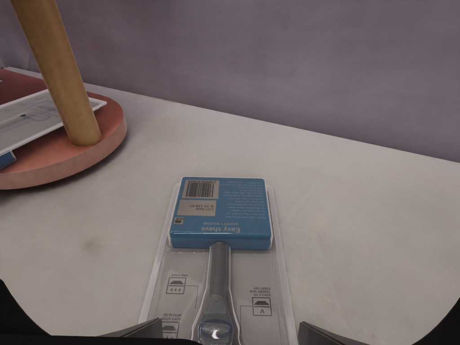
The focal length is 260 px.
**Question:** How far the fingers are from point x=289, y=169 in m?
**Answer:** 0.190 m

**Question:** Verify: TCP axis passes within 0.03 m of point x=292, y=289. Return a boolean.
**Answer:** False

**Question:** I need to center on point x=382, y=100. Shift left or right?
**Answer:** Right

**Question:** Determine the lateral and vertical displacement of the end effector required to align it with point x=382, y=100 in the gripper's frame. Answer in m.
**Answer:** 0.179 m to the right, 0.101 m up

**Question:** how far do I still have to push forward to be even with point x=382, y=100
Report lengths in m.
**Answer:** 0.223 m

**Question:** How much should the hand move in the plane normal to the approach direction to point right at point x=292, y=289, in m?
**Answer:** 0.044 m to the right, 0.017 m down

